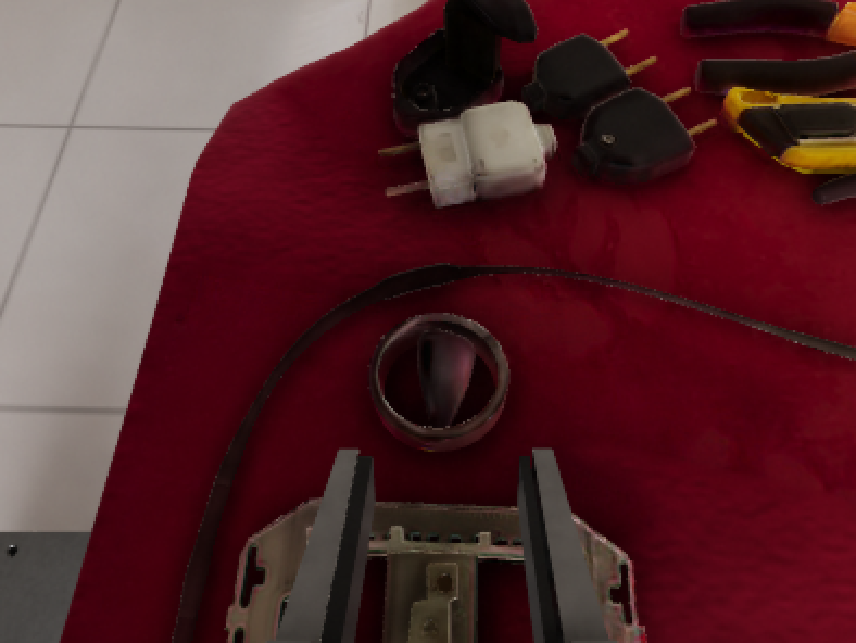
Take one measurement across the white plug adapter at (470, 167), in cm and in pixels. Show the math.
True size ≈ 3.6 cm
Opposite edges: (461, 113), (476, 201)
Size in the image = sqrt((476 - 461)^2 + (201 - 113)^2) = 89 px
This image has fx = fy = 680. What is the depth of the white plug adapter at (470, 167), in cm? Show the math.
Depth = focal length * true size / size in the image = 680 * 3.6 / 89 = 27.5 cm
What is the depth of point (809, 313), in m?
0.245
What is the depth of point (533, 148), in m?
0.259
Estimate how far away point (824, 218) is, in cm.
26.5
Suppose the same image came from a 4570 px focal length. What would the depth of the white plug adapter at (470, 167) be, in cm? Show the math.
Depth = focal length * true size / size in the image = 4570 * 3.6 / 89 = 184.9 cm
